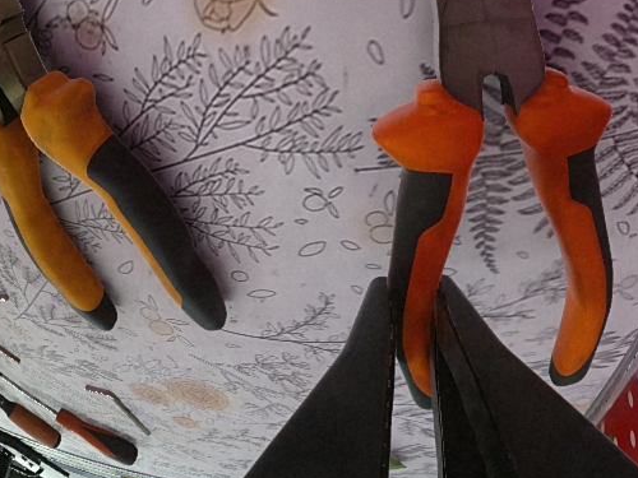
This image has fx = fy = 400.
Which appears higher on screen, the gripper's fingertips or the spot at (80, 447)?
The gripper's fingertips.

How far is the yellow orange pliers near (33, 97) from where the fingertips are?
Around 116 mm.

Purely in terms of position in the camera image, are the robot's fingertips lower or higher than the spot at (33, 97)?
Lower.

